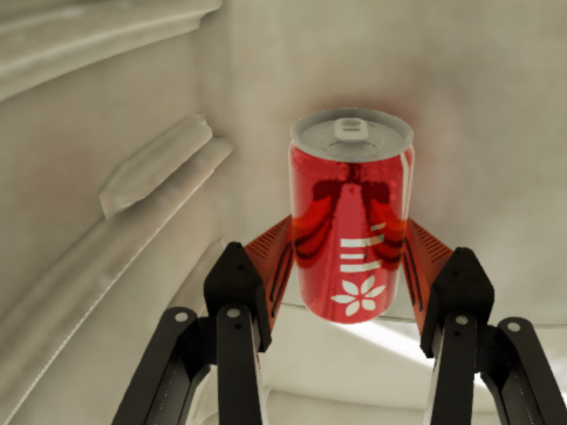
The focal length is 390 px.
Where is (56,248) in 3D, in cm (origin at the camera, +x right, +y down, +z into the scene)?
(-8.3, 1.5, 12.8)

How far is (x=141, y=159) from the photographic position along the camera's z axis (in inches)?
6.61

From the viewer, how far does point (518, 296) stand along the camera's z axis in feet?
0.789

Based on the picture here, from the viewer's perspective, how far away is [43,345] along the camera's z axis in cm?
10.7

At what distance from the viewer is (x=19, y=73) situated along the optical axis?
0.096m

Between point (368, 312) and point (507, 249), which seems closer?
point (368, 312)

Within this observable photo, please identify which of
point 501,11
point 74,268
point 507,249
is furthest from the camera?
point 507,249

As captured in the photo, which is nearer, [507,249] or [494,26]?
[494,26]

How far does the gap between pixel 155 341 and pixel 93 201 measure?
0.061 metres

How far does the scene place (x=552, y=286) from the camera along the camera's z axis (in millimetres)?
228

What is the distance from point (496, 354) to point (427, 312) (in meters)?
0.032

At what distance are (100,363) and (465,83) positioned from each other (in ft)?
0.723

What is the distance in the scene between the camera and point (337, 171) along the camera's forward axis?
148 millimetres

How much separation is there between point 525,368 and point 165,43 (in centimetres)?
19.8

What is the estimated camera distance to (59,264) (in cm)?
12.7

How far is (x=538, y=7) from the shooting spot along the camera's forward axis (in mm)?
145

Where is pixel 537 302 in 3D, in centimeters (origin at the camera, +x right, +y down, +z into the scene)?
(18.0, 7.1, 23.9)
